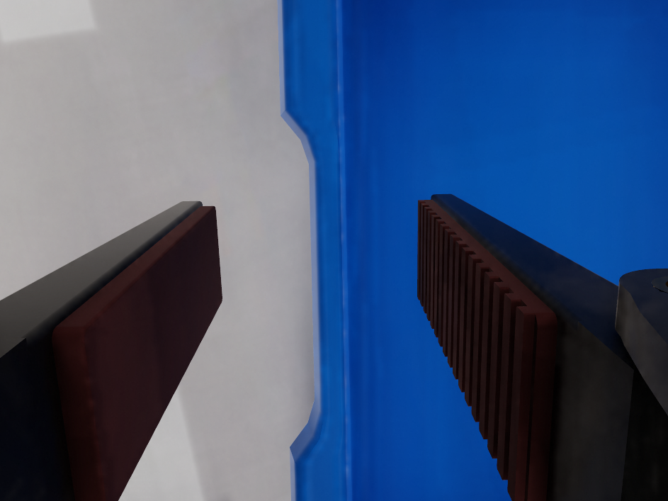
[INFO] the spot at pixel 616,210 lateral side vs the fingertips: right
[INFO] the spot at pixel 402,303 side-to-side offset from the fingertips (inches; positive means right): 1.2
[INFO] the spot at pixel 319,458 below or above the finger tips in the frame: below
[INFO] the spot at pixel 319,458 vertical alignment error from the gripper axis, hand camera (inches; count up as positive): -2.1
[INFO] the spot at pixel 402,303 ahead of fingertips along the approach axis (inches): 3.6
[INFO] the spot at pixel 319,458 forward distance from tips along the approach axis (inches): 0.3
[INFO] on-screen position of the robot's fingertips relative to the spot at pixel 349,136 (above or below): below
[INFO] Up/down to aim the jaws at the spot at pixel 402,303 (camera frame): down
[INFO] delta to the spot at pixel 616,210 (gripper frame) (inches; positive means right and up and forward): [4.7, -0.5, 4.4]
